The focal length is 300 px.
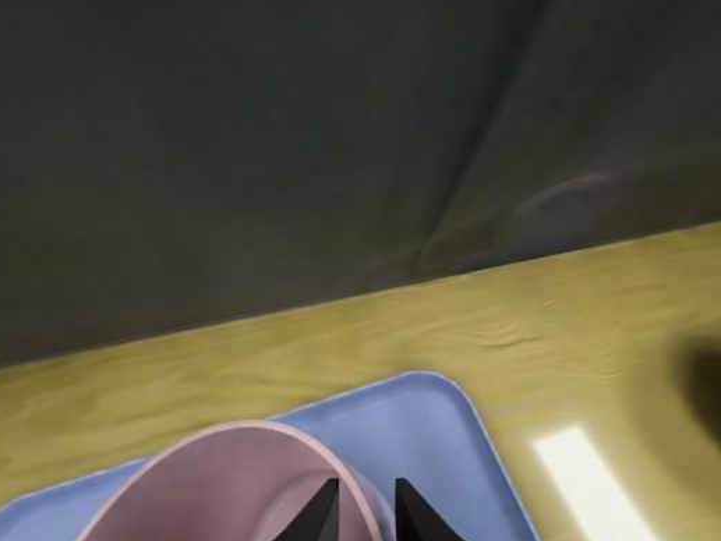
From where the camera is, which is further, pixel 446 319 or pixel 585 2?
pixel 446 319

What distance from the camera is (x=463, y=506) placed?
15.8cm

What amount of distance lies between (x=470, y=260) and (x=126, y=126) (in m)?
0.228

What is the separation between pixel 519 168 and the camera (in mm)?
145

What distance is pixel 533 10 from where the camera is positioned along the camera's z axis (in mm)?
89

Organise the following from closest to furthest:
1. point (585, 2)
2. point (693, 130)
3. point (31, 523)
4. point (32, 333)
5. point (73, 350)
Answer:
1. point (585, 2)
2. point (693, 130)
3. point (31, 523)
4. point (32, 333)
5. point (73, 350)

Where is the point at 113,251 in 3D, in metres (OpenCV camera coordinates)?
(-0.129, -0.009, 0.160)

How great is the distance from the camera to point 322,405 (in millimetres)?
193

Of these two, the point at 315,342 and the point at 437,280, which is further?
the point at 437,280

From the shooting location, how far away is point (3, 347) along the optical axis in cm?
23.0

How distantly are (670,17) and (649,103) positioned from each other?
4.7cm

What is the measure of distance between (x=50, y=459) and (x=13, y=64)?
10.14 inches

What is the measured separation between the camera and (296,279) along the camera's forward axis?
21.4 cm

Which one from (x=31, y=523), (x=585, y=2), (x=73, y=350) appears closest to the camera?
(x=585, y=2)

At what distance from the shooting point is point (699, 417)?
172mm

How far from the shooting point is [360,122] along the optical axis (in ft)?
0.363

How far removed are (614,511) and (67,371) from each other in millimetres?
395

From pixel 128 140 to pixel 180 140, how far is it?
0.016 metres

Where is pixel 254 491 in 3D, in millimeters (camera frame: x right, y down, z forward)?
(-46, 97, 129)

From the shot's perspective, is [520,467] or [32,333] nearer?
[520,467]

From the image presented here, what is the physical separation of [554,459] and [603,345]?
90mm

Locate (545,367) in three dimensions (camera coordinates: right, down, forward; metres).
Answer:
(0.129, 0.068, 0.202)

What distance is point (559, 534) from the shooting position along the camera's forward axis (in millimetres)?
149
